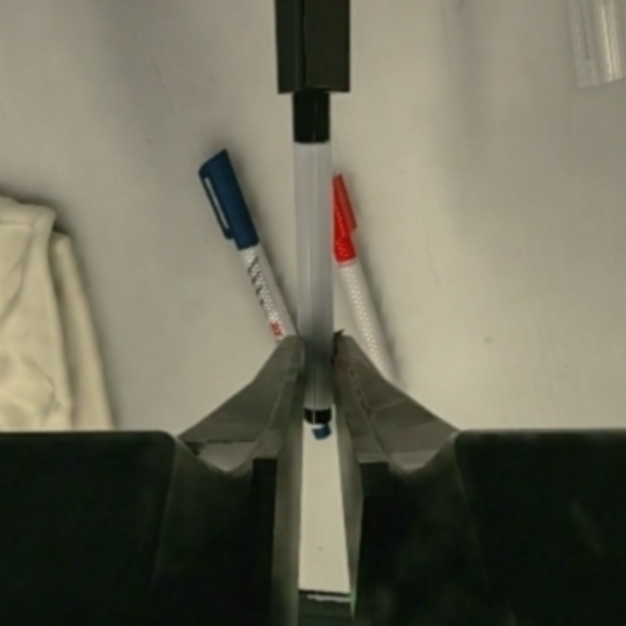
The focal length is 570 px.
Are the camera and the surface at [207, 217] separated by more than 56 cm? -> no
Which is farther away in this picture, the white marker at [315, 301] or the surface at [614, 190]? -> the surface at [614, 190]
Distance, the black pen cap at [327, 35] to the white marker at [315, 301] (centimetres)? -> 5.9 cm
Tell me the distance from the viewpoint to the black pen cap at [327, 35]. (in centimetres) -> 12.1 cm
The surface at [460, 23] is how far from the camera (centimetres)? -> 19.2 cm
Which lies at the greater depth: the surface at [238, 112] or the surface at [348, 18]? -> the surface at [238, 112]
